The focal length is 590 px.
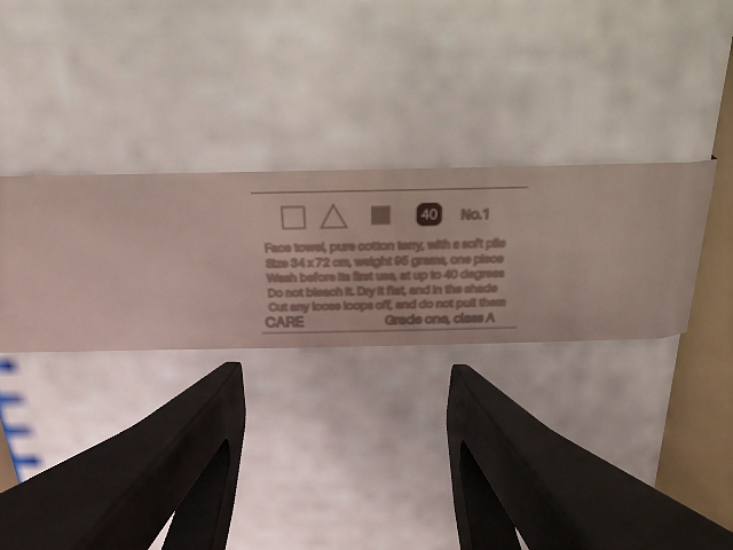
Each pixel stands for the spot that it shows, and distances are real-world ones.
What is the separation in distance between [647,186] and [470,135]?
40 millimetres

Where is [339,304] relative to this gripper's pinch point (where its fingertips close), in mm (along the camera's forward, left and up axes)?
(19, 2, 16)

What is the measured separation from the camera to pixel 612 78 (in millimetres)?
120

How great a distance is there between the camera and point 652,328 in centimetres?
13.7

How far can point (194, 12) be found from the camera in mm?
113

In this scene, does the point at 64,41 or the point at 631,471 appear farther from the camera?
the point at 631,471

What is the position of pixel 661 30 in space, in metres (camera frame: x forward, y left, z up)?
(0.117, -0.058, 0.048)

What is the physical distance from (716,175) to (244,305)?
0.125 meters

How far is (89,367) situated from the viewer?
0.460ft

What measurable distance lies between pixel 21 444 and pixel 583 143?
151 mm

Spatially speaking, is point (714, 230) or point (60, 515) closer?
point (60, 515)

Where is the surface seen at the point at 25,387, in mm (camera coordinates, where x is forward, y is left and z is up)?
(142, 82, -27)

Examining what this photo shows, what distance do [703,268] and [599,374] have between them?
50mm

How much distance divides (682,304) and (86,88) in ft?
0.451

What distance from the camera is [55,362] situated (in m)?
0.140

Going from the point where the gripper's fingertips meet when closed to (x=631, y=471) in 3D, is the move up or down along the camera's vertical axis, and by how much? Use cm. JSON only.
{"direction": "down", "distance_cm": 2.8}

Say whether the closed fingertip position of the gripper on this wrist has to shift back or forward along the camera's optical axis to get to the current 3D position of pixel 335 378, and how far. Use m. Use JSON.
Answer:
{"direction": "forward", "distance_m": 0.027}

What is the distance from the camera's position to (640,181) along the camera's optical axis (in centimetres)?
12.6

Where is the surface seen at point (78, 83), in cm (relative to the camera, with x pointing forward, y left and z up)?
(11.7, 5.7, 3.8)

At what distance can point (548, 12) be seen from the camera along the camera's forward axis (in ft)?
0.377

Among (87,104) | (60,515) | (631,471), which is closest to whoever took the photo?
(60,515)

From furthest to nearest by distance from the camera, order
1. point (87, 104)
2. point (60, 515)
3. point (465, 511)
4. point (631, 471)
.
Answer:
1. point (631, 471)
2. point (87, 104)
3. point (465, 511)
4. point (60, 515)

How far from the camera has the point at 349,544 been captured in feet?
0.521

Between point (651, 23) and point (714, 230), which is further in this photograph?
point (714, 230)

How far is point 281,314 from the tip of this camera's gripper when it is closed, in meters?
0.028

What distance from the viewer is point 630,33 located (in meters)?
0.117
